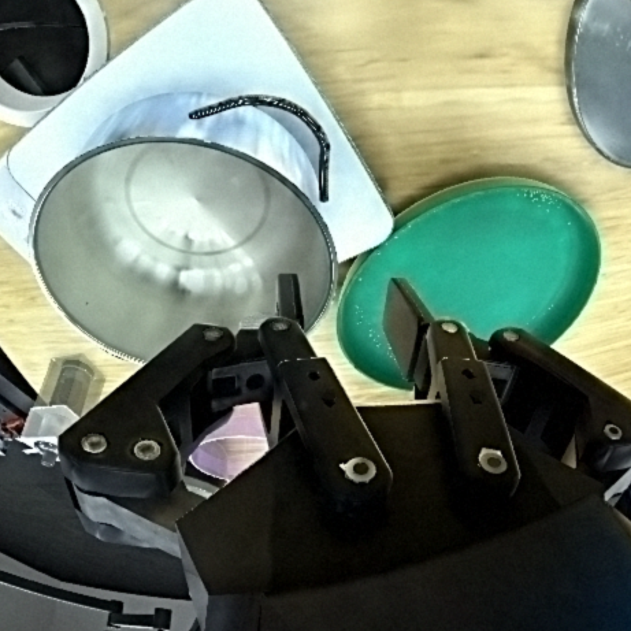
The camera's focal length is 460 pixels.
Operator: Kindly provide the distance between the spot at pixel (111,66) and the silver pot at (115,240). Answer in centimetres.
Robot: Approximately 9.1 cm.
Operator: What's the depth to the silver pot at (115,240) in centimetres?
Robot: Approximately 21.4 cm.
Operator: What's the depth to the spot at pixel (285,208) in centimetres?
Robot: Approximately 21.2 cm.
Operator: Check if the spot at pixel (505,192) is closer to camera than the spot at pixel (34,244).
Robot: No.
Operator: The spot at pixel (81,189) and the spot at pixel (433,383): which is further from the camera?
Robot: The spot at pixel (81,189).
Operator: Less than 7 cm from the camera: is that where the spot at pixel (111,66) is?
Robot: No.
Operator: Say how far the spot at pixel (81,189) is from the spot at pixel (433,383). Answer in centimetres.
Robot: Approximately 17.2 cm.
Operator: Calculate the distance from the spot at pixel (285,208) to the spot at pixel (34,244). Answer in centimetres.
Robot: Approximately 11.4 cm.
